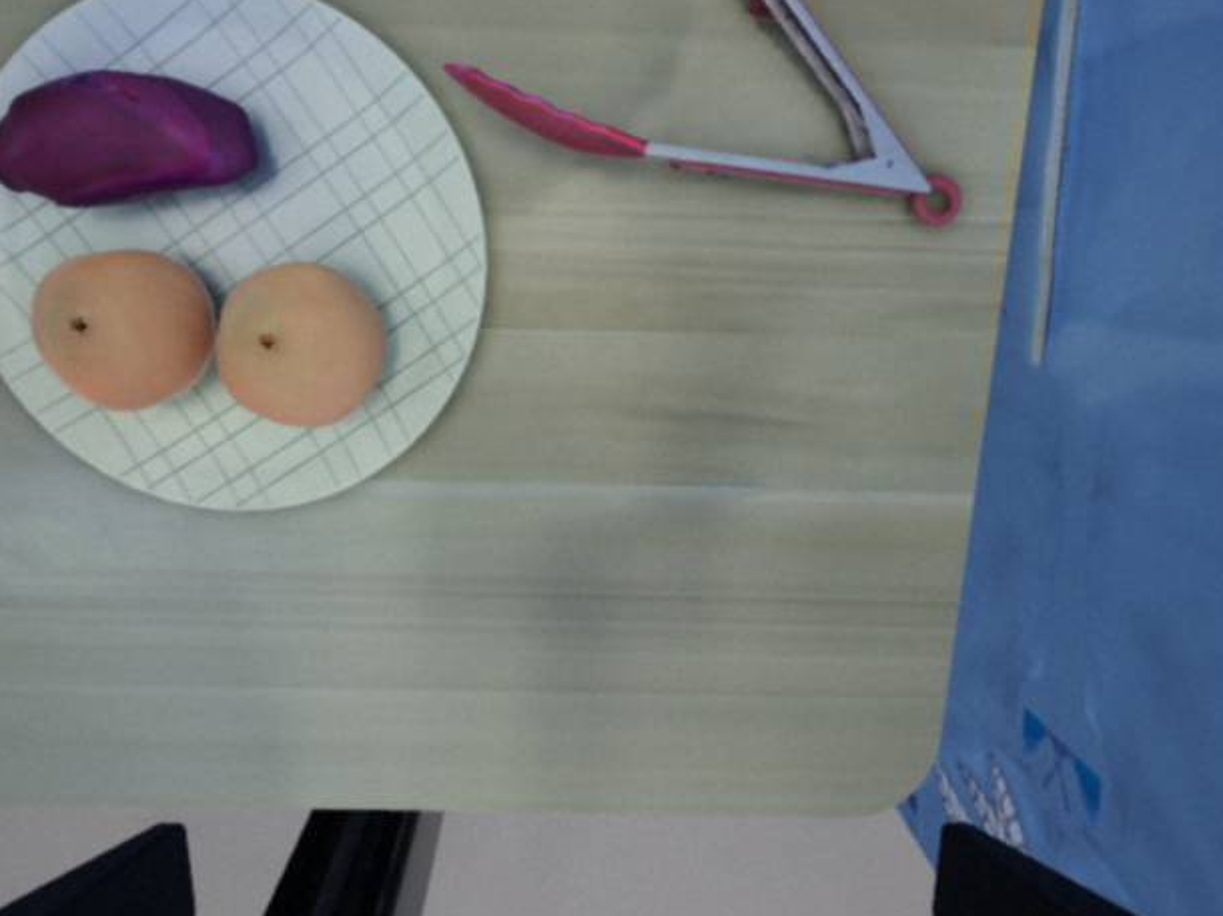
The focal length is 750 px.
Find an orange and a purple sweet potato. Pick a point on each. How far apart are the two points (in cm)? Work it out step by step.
Orange: at (281, 343), depth ≈ 31.4 cm
Purple sweet potato: at (175, 149), depth ≈ 31.6 cm
Gap across the image ≈ 9.4 cm
Depth gap = 31.6 − 31.4 = 0.2 cm
Total distance = √(gap across the image² + depth gap²) = √(9.4² + 0.2²) = 9.4 cm
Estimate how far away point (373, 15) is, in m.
0.35
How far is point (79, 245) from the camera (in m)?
0.36
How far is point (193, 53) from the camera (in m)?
0.35
